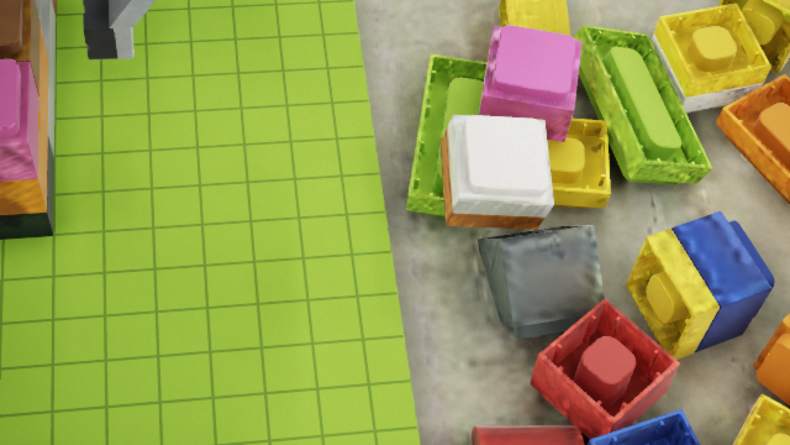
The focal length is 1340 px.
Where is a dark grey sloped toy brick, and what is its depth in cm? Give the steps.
Location: (548, 286)
Edges: (491, 290), (600, 273)
Size in the image = √((600 - 491)² + (290 - 273)²) = 110 px
True size ≈ 3.8 cm
Distance = focal length × true size / size in the image = 1340 × 3.8 / 110 = 46.3 cm
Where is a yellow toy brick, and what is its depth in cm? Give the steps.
Location: (686, 42)
Edges: (666, 74), (752, 32)
Size in the image = √((752 - 666)² + (74 - 32)²) = 96 px
True size ≈ 3.5 cm
Distance = focal length × true size / size in the image = 1340 × 3.5 / 96 = 48.9 cm
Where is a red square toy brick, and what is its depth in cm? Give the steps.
Location: (601, 375)
Edges: (563, 415), (642, 330)
Size in the image = √((642 - 563)² + (415 - 330)²) = 116 px
True size ≈ 3.7 cm
Distance = focal length × true size / size in the image = 1340 × 3.7 / 116 = 42.7 cm
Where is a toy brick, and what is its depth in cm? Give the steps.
Location: (683, 307)
Edges: (643, 315), (756, 249)
Size in the image = √((756 - 643)² + (315 - 249)²) = 131 px
True size ≈ 4.4 cm
Distance = focal length × true size / size in the image = 1340 × 4.4 / 131 = 45.0 cm
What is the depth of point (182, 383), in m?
0.419
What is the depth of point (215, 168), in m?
0.464
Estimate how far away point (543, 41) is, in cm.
46.8
